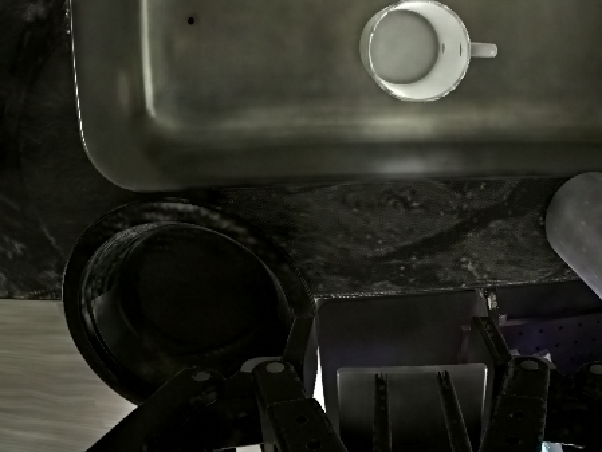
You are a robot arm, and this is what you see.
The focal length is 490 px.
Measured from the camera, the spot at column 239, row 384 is 12.8 cm away.
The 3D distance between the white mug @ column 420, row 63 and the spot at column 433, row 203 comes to 16.1 cm.
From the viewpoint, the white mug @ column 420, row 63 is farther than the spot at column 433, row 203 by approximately 9.3 cm.
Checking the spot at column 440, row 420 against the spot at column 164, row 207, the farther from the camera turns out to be the spot at column 164, row 207.
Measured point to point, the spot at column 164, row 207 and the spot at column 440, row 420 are 22.4 cm apart.
